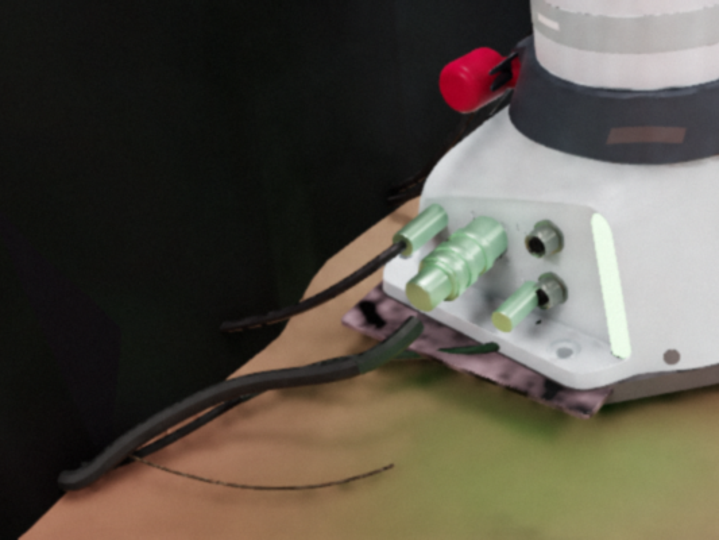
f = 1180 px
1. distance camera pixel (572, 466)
~21.9 inches
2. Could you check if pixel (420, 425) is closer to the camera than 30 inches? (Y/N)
Y
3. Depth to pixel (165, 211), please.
~23.5 inches
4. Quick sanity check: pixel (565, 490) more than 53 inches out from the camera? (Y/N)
N
